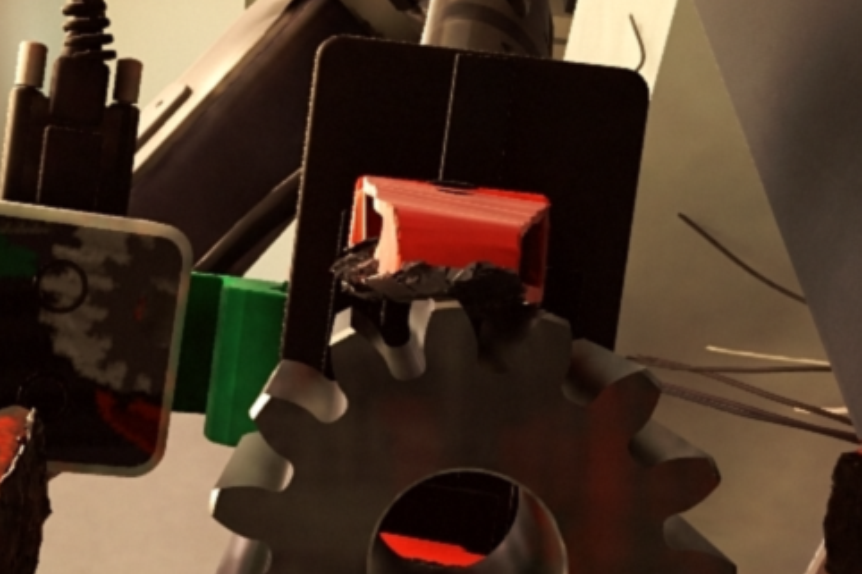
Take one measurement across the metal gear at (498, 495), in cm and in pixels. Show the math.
Physical size ≈ 3.9 cm
Endpoints: (211, 495), (709, 495)
Apparent size = 709 − 211 = 498 px
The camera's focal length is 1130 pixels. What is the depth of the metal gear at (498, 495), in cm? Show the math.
Depth = focal length × physical size ÷ apparent size = 1130 × 3.9 ÷ 498 = 8.8 cm
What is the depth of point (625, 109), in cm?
16.9
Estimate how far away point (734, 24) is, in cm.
73.9
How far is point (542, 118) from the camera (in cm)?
17.1
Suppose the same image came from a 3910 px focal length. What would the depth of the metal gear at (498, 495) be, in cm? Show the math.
Depth = focal length × physical size ÷ apparent size = 3910 × 3.9 ÷ 498 = 30.6 cm
